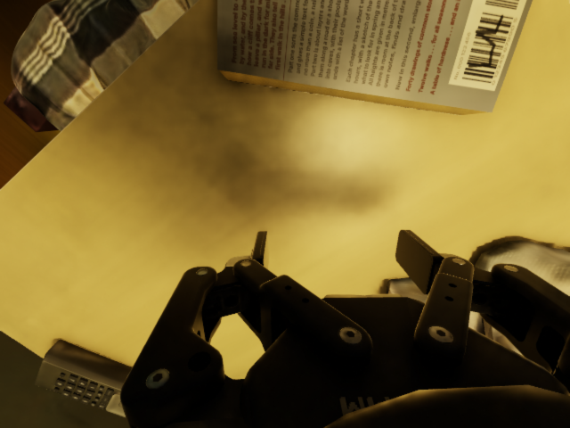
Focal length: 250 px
[request] How far from the camera would you say the black remote control seen at (x=69, y=378) is (millimetres)?
[reply] 249
[request] what is distance of the spot at pixel (x=548, y=303) to the camera
(in millimetres)
[reply] 87
[request] For the spot at pixel (x=148, y=286) and the spot at pixel (x=180, y=111), which is farther from the camera?
[reply] spot at pixel (x=148, y=286)
[request] Which one is deeper in the image, the spot at pixel (x=104, y=192) or the spot at pixel (x=240, y=365)?
[reply] spot at pixel (x=240, y=365)
